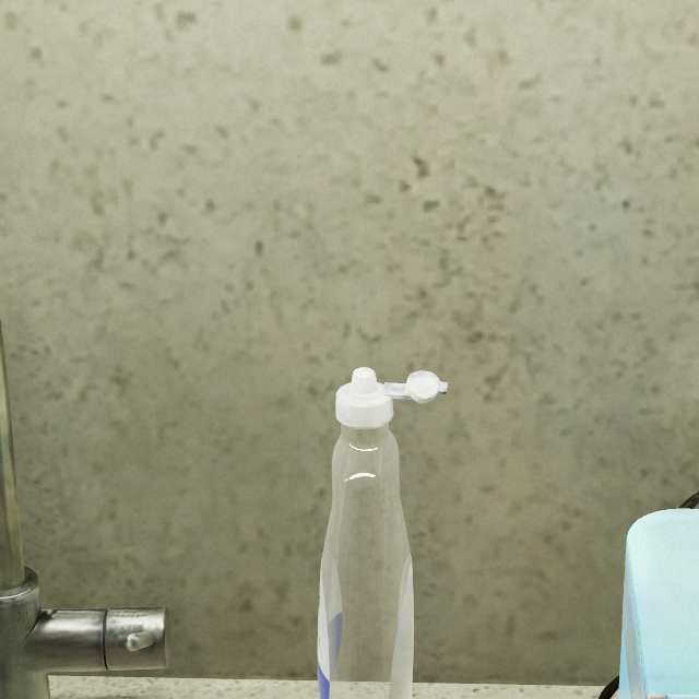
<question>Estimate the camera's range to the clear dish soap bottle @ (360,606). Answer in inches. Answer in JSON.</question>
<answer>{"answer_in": 38.1}</answer>
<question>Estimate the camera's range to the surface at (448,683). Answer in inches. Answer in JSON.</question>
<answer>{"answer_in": 44.1}</answer>
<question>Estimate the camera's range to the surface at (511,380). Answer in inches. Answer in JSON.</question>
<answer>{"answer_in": 40.5}</answer>
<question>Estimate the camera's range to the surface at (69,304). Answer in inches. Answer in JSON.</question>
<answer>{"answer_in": 40.3}</answer>
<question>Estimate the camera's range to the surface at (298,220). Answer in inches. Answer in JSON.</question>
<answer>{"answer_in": 39.1}</answer>
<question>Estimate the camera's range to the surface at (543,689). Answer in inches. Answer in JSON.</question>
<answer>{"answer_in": 43.8}</answer>
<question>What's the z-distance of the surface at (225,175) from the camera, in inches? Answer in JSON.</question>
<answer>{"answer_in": 38.8}</answer>
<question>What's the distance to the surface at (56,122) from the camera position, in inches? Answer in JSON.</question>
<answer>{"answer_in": 38.5}</answer>
